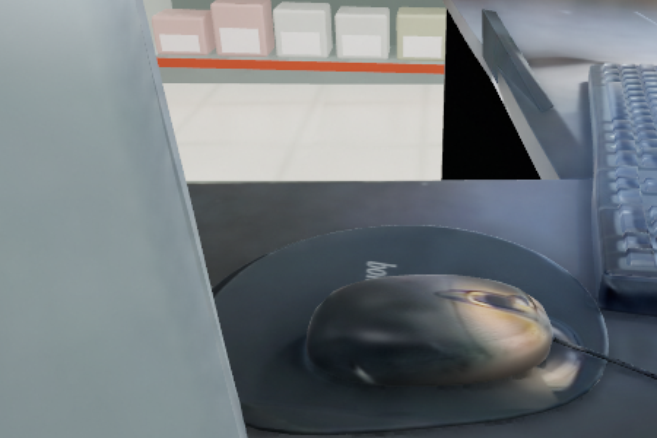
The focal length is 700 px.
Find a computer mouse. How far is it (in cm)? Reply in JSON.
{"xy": [421, 349], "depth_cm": 29.8}
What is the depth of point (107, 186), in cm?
15.2
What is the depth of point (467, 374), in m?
0.304
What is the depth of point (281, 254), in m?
0.405
